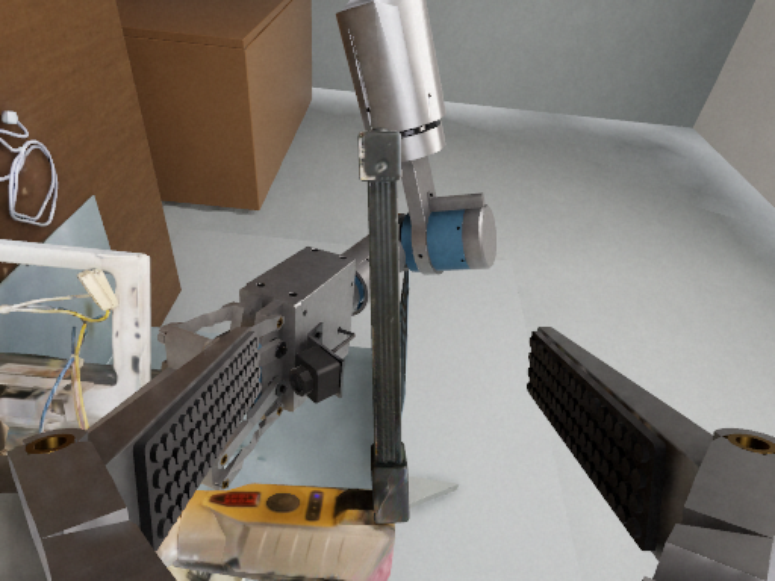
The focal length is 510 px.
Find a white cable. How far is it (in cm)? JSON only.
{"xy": [15, 168], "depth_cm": 60.2}
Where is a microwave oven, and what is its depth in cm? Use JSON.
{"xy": [129, 354], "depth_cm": 36.1}
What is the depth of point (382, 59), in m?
0.39
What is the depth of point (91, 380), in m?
0.38
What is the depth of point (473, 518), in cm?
83.1
